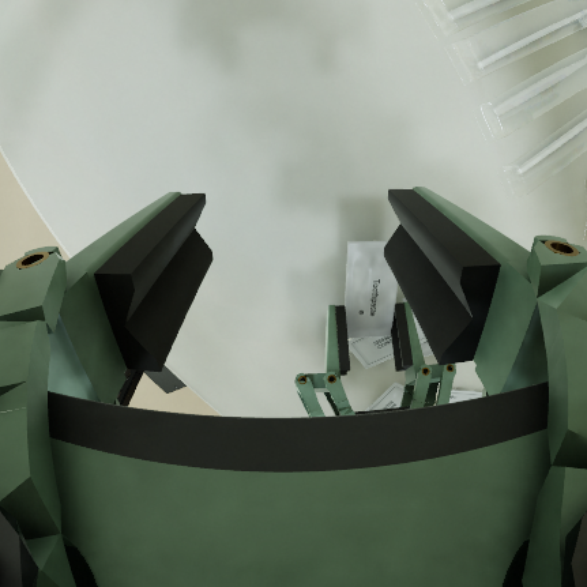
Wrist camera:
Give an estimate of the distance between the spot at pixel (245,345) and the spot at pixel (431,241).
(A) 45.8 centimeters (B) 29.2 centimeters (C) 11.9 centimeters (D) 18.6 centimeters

(B)

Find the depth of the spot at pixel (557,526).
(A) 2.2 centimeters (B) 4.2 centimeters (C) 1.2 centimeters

(C)

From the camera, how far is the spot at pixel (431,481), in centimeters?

2.0 centimeters.

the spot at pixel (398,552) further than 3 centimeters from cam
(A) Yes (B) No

(B)

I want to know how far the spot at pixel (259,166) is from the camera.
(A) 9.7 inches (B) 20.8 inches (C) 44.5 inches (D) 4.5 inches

(A)

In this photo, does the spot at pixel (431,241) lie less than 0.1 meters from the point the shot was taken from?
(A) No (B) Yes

(B)

